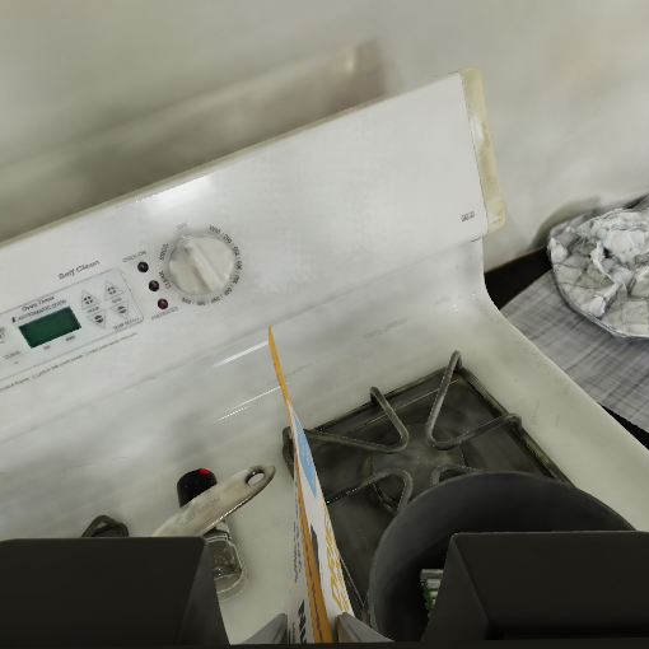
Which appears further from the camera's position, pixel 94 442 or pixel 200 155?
pixel 200 155

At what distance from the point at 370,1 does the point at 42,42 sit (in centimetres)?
35.2

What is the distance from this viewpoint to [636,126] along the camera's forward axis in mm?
948

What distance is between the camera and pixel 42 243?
45.3 centimetres

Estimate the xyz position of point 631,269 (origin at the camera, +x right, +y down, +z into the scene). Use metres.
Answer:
(0.456, -0.081, 0.866)

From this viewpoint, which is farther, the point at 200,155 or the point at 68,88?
the point at 200,155

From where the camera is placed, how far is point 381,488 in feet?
1.749

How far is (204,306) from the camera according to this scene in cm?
51.1

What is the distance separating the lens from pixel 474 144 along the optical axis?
540 mm

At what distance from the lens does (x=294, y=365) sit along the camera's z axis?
630 millimetres

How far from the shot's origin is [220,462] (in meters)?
0.600

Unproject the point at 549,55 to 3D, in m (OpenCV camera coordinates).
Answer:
(0.305, -0.365, 0.802)

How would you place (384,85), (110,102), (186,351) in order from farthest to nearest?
1. (384,85)
2. (110,102)
3. (186,351)

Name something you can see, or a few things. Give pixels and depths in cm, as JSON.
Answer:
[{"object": "oven knob", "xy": [204, 260], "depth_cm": 46.9}, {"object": "mango pack", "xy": [303, 598], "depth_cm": 11.7}, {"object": "grate", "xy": [378, 396], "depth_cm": 57.4}, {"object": "checked cloth", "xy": [611, 265], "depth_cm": 89.1}, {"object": "dark frying pan", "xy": [214, 510], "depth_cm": 41.9}]

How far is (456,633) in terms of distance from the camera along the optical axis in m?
0.048

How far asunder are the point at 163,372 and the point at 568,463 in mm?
378

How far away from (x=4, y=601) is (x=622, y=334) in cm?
84.5

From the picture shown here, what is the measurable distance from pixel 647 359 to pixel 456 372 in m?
0.336
